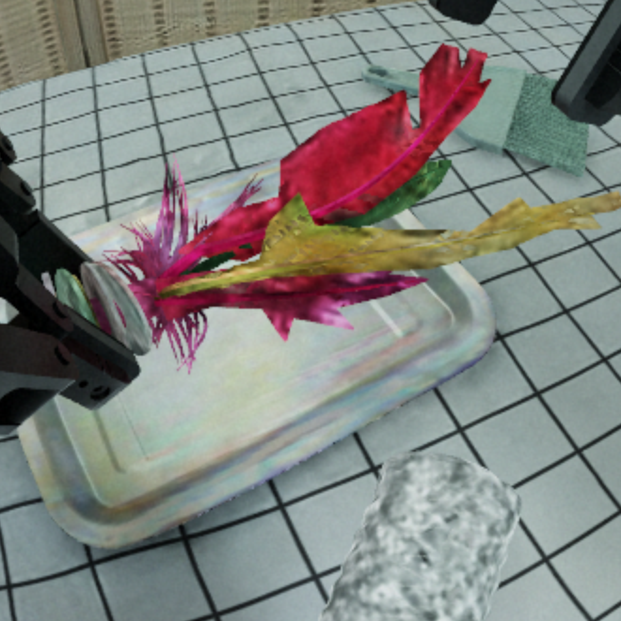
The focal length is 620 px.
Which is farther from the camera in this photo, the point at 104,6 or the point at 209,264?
the point at 104,6

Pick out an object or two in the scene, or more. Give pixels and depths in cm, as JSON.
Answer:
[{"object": "colourful feather shuttlecock", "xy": [309, 217], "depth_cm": 19.5}]

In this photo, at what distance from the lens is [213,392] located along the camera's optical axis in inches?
12.30

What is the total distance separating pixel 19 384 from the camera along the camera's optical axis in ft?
0.385

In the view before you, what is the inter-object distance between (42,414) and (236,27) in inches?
21.84

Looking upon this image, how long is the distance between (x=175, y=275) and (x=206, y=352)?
0.129 meters

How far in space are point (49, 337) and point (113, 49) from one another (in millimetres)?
691

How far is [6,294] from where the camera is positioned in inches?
5.31

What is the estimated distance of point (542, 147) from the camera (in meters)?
0.411

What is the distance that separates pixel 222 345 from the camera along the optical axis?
1.080 ft

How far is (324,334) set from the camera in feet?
1.086

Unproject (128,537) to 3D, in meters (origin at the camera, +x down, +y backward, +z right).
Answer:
(0.101, -0.258, -0.084)

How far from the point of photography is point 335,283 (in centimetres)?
21.9

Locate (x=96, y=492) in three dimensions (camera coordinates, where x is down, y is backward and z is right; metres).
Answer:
(0.088, -0.281, -0.105)

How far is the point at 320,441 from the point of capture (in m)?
0.283

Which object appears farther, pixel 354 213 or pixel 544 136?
pixel 544 136

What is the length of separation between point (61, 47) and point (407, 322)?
608 millimetres

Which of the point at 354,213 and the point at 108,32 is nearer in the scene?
the point at 354,213
